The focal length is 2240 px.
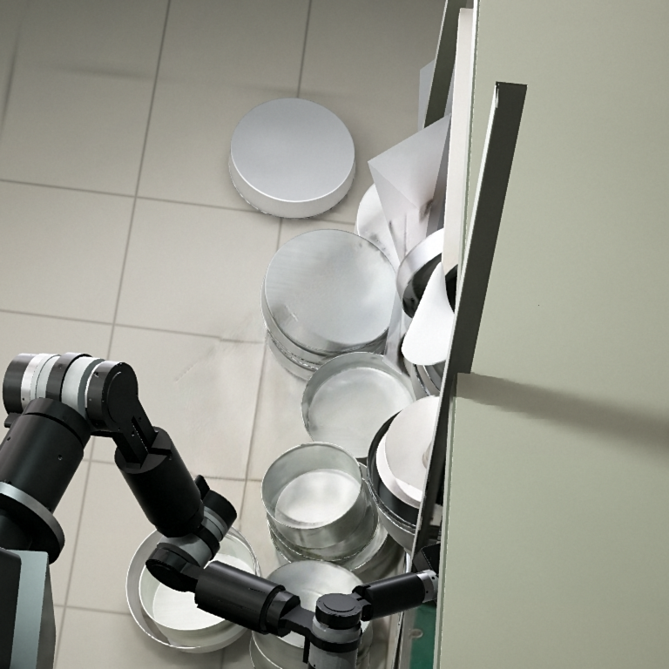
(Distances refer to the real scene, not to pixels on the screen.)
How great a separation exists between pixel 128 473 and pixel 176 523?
0.121m

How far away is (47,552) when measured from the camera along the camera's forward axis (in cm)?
285.3

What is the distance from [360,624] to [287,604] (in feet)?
0.340

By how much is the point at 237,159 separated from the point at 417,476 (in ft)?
4.643

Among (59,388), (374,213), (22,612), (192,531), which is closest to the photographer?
(22,612)

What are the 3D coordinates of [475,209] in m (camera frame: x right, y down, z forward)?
(0.161, -0.143, 2.565)

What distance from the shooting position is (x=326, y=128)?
4.677 meters

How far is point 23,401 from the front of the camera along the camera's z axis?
2.961 metres

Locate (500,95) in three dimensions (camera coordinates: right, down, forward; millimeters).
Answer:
(179, -258, 2416)

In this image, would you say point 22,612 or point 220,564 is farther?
point 220,564

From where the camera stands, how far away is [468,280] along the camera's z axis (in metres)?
2.727

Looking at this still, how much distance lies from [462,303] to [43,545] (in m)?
0.614

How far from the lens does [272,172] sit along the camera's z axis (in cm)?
461.0

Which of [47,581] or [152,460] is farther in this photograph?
[152,460]

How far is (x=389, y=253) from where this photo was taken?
4444 millimetres

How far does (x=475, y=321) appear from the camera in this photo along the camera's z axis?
2806 millimetres

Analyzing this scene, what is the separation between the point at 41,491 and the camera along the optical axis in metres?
2.841

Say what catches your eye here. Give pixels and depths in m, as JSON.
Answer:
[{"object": "silver round disc", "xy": [297, 172], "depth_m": 4.616}]
